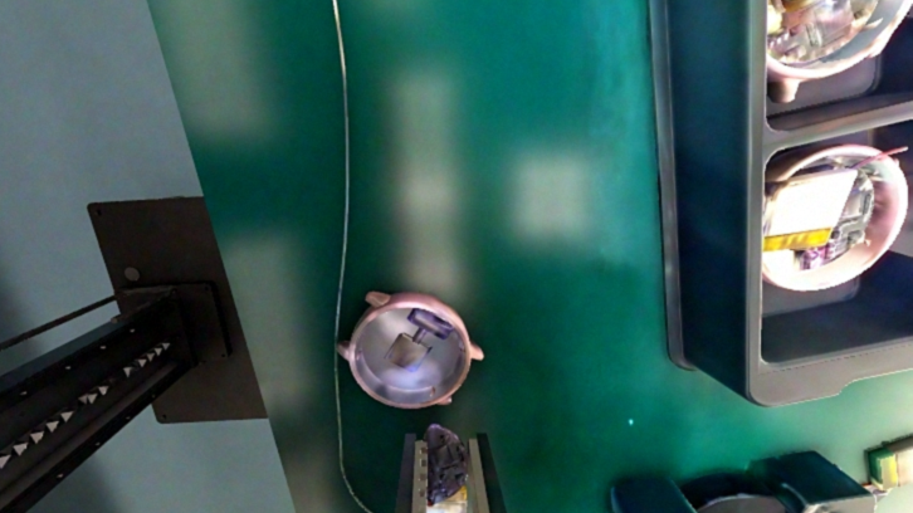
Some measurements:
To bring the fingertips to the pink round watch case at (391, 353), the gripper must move 1.9 centimetres to the left, 2.9 centimetres up and 1.2 centimetres forward.
